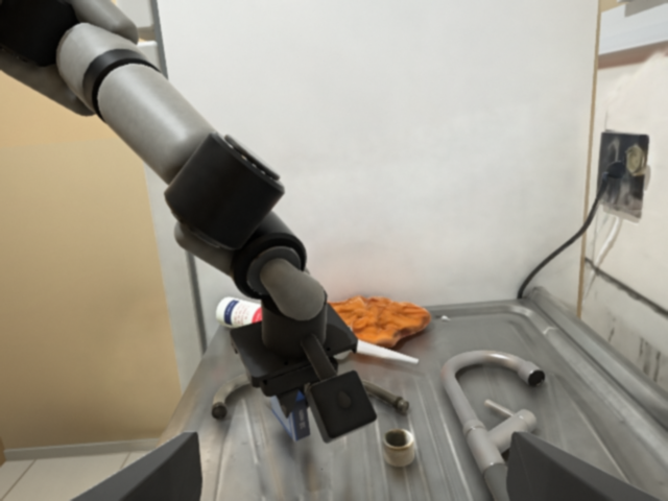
* **the small white ring near <403, 451> depth from viewpoint:** 44.4 cm
* **the curved metal spout pipe near <215, 411> depth from viewpoint:** 54.1 cm
* **the black cord near <577, 236> camera distance:** 68.2 cm
* **point-to-point distance the curved metal spout pipe near <215, 411>–the small white ring near <403, 451>:** 22.1 cm
